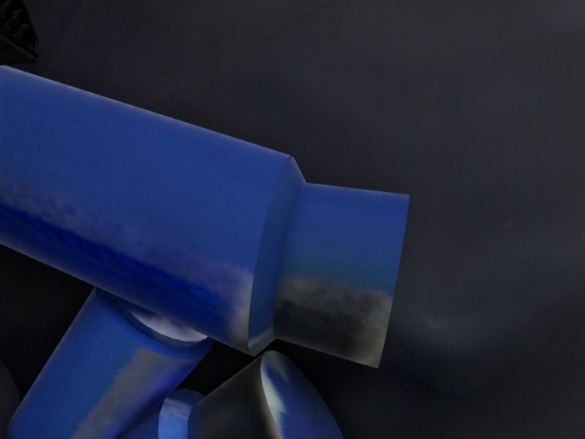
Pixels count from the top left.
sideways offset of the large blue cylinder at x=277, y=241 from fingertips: Right: 6 centimeters
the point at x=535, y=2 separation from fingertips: 22 centimeters
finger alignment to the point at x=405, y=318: Right: 11 centimeters, then down: 3 centimeters
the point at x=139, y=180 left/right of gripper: Right
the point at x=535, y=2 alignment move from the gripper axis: Right: 16 centimeters, then up: 10 centimeters
